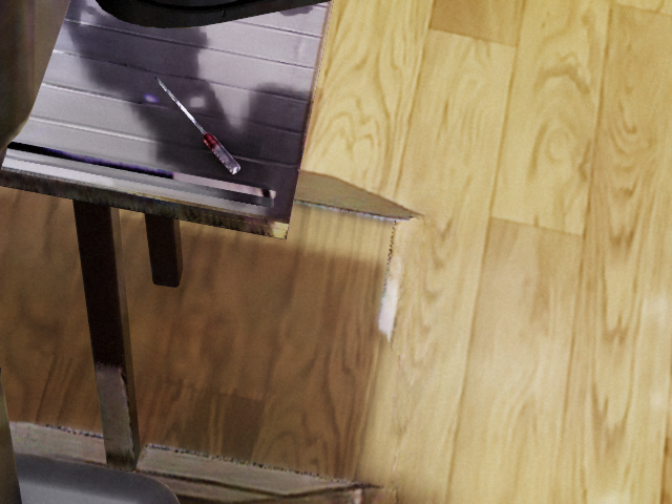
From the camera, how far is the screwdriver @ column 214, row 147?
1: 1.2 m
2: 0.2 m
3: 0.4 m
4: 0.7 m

1

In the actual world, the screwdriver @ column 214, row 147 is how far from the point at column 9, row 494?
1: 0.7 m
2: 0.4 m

2

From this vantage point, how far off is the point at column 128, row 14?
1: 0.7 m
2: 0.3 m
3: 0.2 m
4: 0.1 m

1

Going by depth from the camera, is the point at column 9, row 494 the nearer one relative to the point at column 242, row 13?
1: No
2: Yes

1

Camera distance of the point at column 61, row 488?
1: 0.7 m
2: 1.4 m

2

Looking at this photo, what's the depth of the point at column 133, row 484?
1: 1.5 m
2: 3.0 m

1

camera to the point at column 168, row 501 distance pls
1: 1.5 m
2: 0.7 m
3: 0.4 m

1

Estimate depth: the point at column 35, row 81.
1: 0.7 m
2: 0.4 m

1

